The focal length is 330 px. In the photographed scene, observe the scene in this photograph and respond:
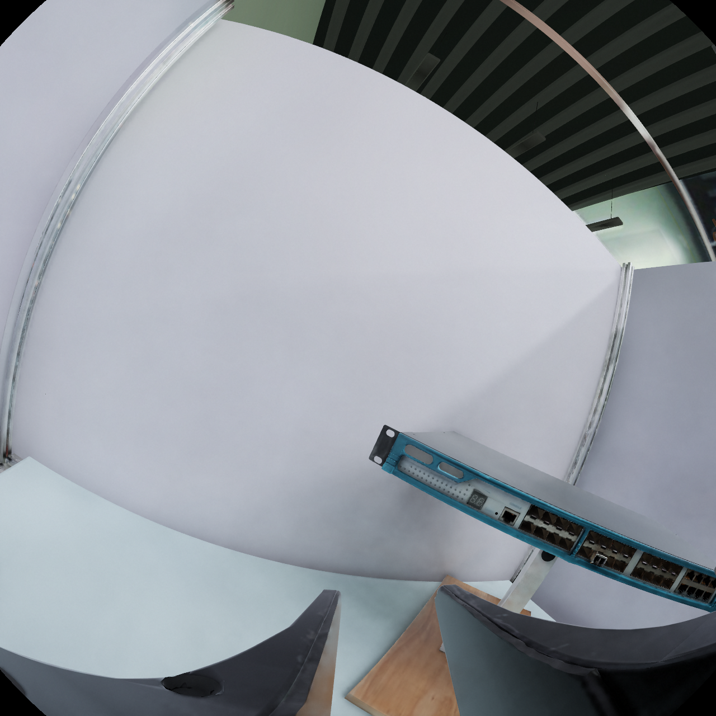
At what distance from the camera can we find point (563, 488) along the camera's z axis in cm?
37.2

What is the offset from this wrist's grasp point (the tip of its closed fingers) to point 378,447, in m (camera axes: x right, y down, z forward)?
(0.012, 0.022, 0.249)

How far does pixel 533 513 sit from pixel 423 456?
125 millimetres

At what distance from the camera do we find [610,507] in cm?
34.4

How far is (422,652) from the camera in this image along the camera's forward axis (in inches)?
13.18

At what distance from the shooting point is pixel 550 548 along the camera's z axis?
227mm

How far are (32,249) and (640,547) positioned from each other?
83.2 cm

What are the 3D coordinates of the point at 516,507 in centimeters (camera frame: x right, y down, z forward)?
(14.6, 13.8, 25.6)

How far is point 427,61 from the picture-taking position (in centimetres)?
109.7

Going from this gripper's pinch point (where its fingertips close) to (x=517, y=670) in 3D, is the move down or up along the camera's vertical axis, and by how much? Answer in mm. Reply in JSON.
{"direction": "up", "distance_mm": 17}

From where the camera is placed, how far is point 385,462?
0.320m

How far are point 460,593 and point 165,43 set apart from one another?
75.1cm

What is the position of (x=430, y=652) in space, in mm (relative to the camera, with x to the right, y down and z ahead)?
(107, 436, 337)

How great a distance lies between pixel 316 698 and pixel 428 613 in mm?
578

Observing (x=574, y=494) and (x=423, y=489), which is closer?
(x=423, y=489)

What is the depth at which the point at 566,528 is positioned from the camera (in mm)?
227

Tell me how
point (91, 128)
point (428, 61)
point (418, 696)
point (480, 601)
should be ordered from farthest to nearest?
point (428, 61) > point (91, 128) > point (418, 696) > point (480, 601)

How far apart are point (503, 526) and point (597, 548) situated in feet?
0.327

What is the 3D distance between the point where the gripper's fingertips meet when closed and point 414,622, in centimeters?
49.2

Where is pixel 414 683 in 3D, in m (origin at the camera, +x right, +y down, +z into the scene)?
(0.072, 0.419, 0.267)

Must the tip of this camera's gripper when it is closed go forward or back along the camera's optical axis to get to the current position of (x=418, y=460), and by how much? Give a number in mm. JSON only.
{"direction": "forward", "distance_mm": 222}

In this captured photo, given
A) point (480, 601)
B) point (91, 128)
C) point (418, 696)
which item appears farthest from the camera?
point (91, 128)

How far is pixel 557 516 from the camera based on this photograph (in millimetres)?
234

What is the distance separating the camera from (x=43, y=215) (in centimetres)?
29.2

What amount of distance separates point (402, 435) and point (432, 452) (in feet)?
0.116

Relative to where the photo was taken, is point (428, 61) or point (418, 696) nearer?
point (418, 696)

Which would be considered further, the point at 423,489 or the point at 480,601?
the point at 423,489
